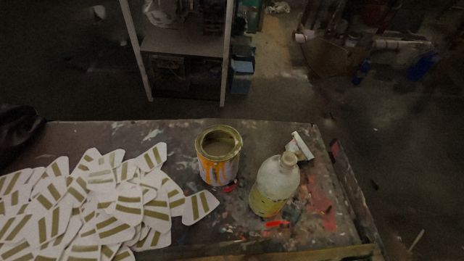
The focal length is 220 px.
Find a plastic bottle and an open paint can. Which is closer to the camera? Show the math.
Plastic bottle: at (275, 178), depth: about 44.1 cm
Open paint can: at (213, 146), depth: about 62.3 cm
Depths: 44.1 < 62.3
Closer to the camera: plastic bottle
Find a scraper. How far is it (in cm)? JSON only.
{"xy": [309, 156], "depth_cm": 69.2}
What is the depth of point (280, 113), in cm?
194.5
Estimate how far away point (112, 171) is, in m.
0.607
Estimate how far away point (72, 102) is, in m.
1.795
